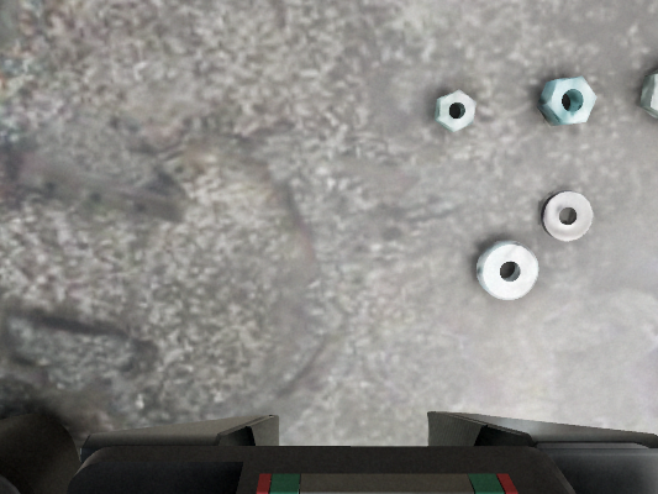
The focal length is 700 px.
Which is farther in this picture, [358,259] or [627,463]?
[358,259]

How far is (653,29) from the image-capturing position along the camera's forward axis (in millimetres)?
255

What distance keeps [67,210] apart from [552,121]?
0.181 metres

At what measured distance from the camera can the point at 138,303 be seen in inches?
10.44

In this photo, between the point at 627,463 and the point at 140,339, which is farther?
the point at 140,339

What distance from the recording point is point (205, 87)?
10.02 inches

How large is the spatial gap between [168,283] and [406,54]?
0.122 meters

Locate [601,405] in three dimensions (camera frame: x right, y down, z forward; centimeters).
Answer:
(10.6, 6.2, 27.4)

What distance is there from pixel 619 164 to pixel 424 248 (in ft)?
0.258

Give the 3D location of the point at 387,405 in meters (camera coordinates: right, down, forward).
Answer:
(0.022, 0.061, 0.272)

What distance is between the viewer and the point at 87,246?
0.262 metres

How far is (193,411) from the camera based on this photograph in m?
0.271

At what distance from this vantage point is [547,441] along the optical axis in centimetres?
10.5

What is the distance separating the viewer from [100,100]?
0.255 m

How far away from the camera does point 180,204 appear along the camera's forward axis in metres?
0.260

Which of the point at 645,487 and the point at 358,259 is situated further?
the point at 358,259

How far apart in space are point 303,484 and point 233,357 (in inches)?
7.13
